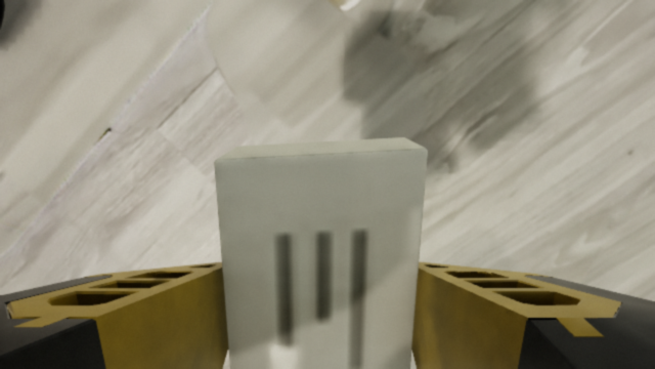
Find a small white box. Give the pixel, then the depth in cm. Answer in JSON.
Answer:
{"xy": [345, 294], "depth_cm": 8.9}

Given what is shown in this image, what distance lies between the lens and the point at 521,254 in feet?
1.241

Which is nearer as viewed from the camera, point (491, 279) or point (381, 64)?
point (491, 279)

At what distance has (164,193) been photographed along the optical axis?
1.148 feet

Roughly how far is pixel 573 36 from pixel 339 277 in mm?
356

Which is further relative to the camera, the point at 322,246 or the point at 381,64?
the point at 381,64

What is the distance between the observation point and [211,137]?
33.5cm

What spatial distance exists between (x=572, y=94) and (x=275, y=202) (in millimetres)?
362

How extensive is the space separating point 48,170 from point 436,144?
15.23 inches

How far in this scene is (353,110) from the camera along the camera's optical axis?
33.0 centimetres

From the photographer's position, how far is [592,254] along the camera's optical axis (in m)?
0.380

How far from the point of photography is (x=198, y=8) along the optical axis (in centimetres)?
30.2

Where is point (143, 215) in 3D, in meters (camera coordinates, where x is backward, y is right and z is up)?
(-0.357, -0.191, -0.032)

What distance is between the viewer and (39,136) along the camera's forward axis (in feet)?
1.087

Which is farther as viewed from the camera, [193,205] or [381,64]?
[193,205]

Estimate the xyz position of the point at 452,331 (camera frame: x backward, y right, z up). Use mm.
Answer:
(-67, 25, -29)

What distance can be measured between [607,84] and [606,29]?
0.050 metres

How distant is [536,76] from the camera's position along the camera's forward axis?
0.324m
